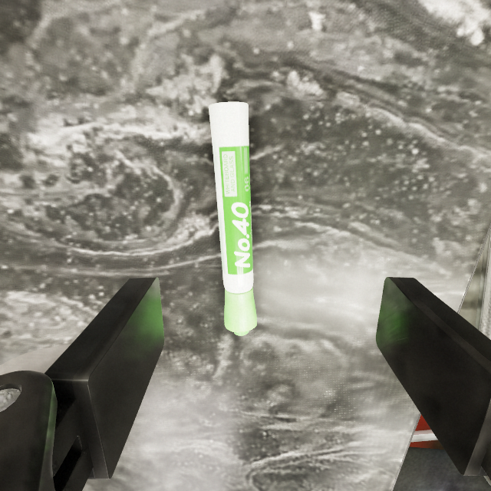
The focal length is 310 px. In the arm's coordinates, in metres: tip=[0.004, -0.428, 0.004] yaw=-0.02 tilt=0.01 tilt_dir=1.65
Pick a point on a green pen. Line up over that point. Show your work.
Green pen: pixel (234, 244)
Spot straight below the gripper: (257, 228)
Gap right in the image ≈ -0.012 m
Gap up in the image ≈ -0.003 m
Image right, in the arm's axes = (cos(yaw), sin(yaw)) = (cos(-0.02), sin(-0.02)) = (1.000, -0.020)
Image up, in the arm's axes = (-sin(yaw), cos(yaw)) = (0.020, 1.000)
Move = gap right × image right + gap up × image up = -0.012 × (1.000, -0.020) + (-0.003) × (0.020, 1.000) = (-0.012, -0.003) m
New position = tip + move = (0.004, -0.428) + (-0.012, -0.003) = (-0.008, -0.431) m
Distance to move = √((-0.012)² + (-0.003)²) = 0.012 m
Lined up before moving (within 0.02 m)? 0.012 < 0.02, so yes
